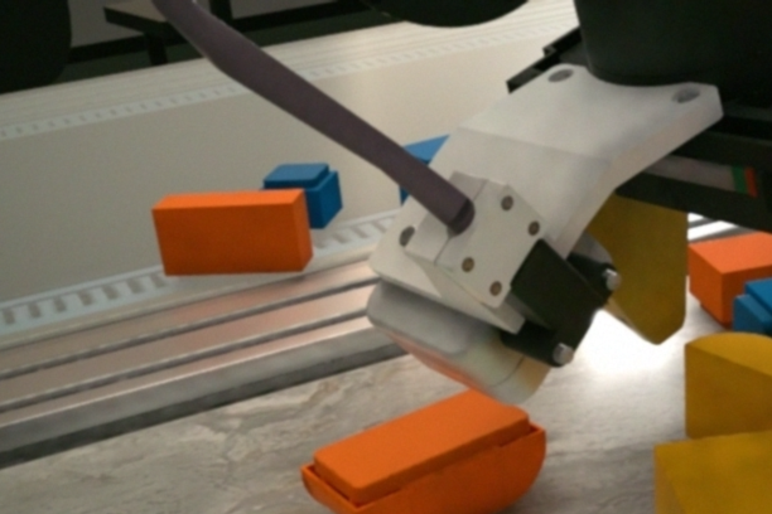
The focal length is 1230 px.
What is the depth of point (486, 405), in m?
0.357
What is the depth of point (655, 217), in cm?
35.4
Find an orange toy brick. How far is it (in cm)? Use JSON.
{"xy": [274, 239], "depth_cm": 52.8}
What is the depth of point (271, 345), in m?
0.475
